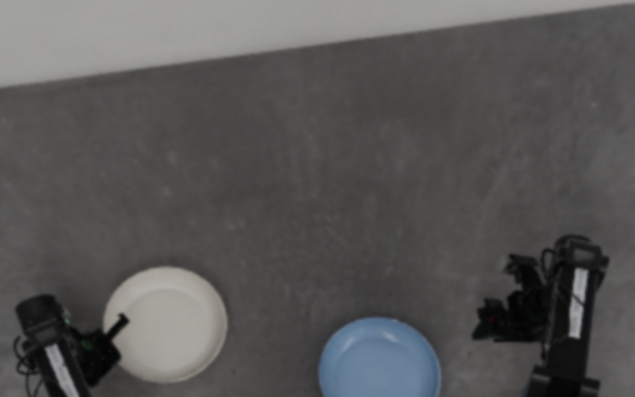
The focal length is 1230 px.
Query: Distance of the blue plate at column 360, row 363 from the lens?
Result: Around 203 cm.
Query: Camera-to-spot at pixel column 12, row 18 range?
Result: Around 208 cm.
Query: Check whether the distance from the camera to the spot at pixel column 520, row 208 exceeds 500 cm. Yes or no?
Result: No.
Query: How much distance separates the camera from the spot at pixel column 238, row 260?
Result: Around 210 cm.
